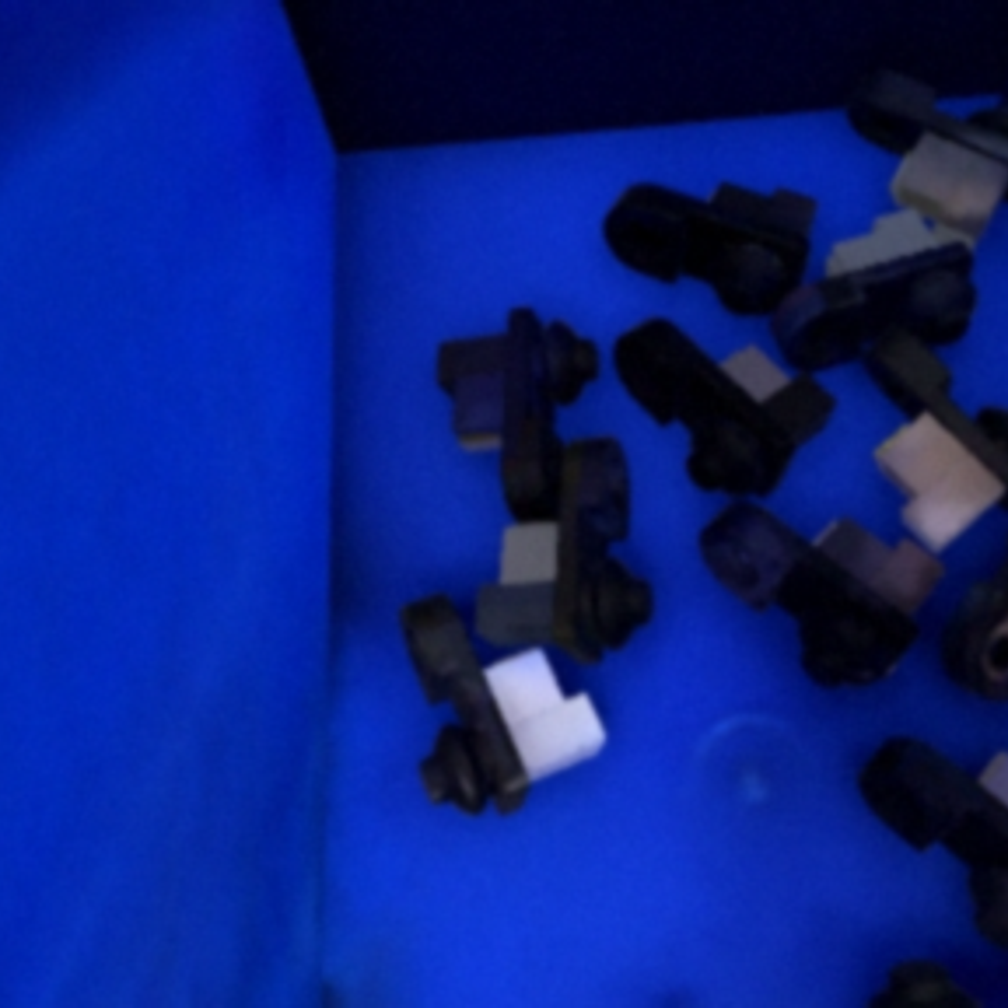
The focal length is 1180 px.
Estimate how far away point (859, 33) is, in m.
0.274
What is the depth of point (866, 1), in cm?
26.5
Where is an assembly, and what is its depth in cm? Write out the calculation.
Location: (806, 330)
Opposite edges: (777, 307), (972, 268)
Size in pixels = √((972 - 777)² + (307 - 268)²) = 199 px
Physical size ≈ 4.5 cm
Distance from the camera = focal length · physical size / size in pixels = 1180 · 4.5 / 199 = 26.7 cm
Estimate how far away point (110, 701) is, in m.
0.143
